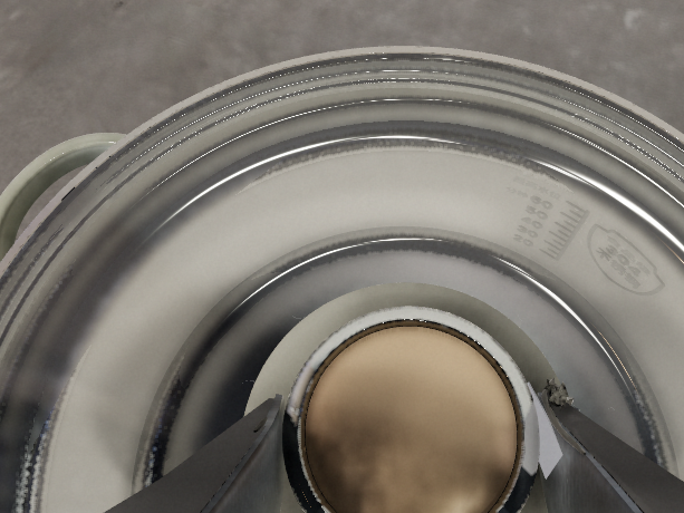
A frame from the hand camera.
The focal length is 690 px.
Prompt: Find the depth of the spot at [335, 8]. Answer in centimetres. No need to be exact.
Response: 39 cm

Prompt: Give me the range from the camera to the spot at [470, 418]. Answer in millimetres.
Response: 117 mm

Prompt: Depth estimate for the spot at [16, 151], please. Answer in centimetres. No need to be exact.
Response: 38 cm

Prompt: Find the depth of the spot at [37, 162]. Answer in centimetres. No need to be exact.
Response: 23 cm

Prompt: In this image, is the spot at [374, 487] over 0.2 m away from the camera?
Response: no

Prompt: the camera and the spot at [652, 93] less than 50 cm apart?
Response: yes

